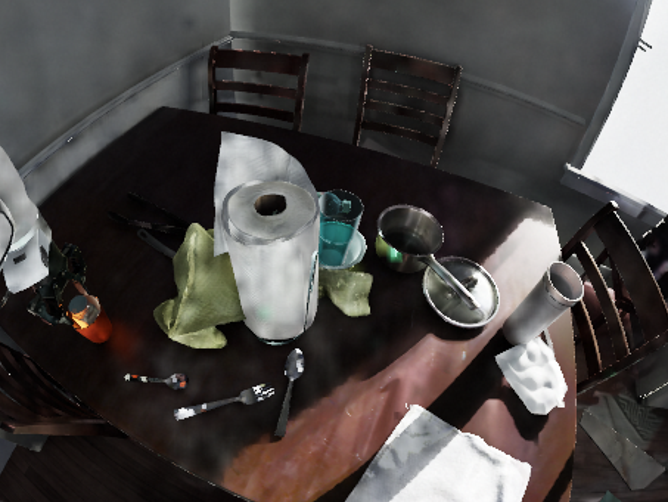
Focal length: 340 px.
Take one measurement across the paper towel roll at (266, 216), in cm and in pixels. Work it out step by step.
True span ≈ 34.4 cm
Endpoints: (266, 141), (266, 338)
Span in pixels = 338 - 141 = 197 px
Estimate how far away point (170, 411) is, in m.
0.511
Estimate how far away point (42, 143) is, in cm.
79.5
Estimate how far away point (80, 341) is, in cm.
57.7
